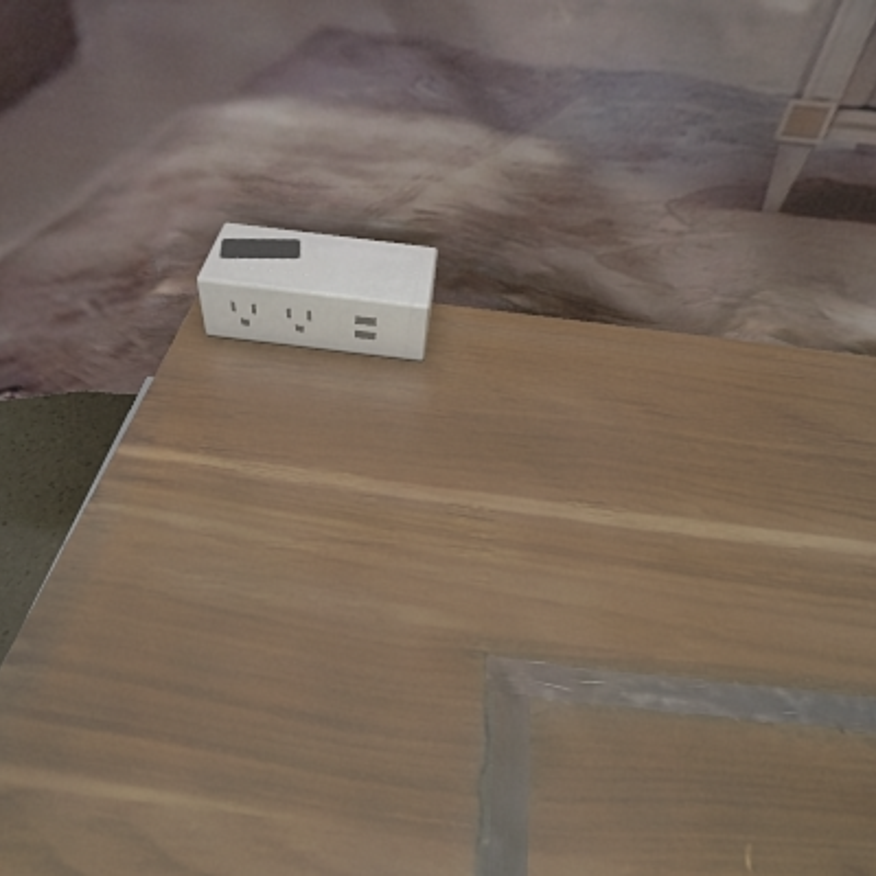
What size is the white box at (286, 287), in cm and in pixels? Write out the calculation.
Real size ≈ 14.0 cm
Endpoints: (197, 277), (431, 305)
Apparent size = √((431 - 197)² + (305 - 277)²) = 236 px
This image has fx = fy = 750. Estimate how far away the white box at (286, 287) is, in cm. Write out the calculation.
Distance from the camera = focal length · real size / apparent size = 750 · 14.0 / 236 = 44.5 cm
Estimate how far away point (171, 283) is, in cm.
53.5
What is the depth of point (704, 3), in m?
0.405
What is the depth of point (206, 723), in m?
0.314
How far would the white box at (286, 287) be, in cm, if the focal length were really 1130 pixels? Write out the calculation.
Distance from the camera = focal length · real size / apparent size = 1130 · 14.0 / 236 = 67.0 cm
